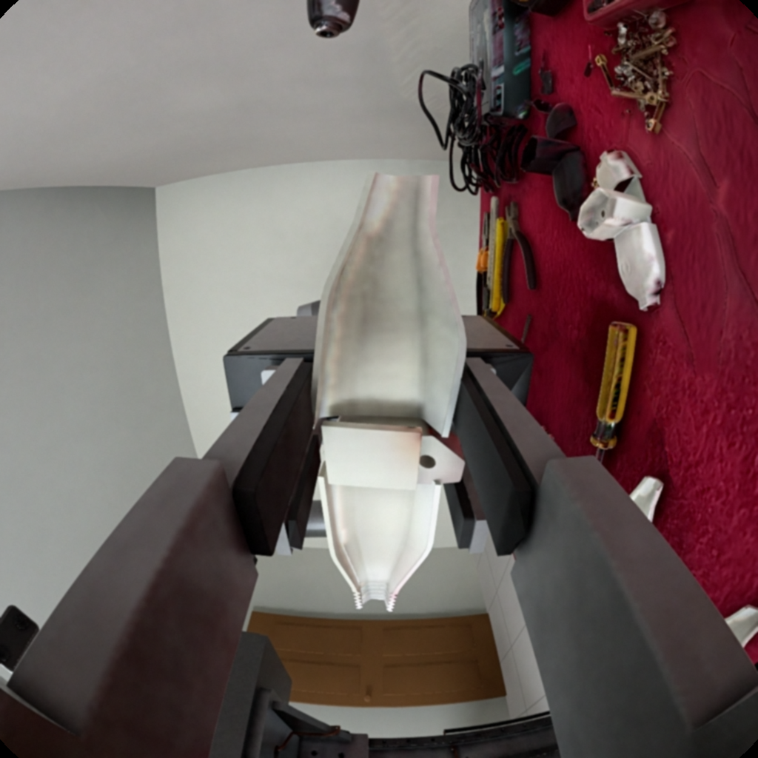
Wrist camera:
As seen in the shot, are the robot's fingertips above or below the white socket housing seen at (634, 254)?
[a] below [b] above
a
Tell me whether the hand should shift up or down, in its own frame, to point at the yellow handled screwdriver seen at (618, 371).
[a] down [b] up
a
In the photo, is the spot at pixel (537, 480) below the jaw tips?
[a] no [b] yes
b
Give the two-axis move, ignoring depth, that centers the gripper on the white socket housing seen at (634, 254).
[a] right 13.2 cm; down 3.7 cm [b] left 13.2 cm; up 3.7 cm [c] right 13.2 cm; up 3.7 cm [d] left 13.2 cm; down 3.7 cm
c
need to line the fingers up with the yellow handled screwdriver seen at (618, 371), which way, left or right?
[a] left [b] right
b
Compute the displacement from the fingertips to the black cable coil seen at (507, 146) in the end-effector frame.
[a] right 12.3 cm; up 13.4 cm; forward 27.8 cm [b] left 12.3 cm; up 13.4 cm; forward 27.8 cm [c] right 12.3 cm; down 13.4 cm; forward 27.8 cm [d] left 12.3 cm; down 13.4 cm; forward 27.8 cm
a
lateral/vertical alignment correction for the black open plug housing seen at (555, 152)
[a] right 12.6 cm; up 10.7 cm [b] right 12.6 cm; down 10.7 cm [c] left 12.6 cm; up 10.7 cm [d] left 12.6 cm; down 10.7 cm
a
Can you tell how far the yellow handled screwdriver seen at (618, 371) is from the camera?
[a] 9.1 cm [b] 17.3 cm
b
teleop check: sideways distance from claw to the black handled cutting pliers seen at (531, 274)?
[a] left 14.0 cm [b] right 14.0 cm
b
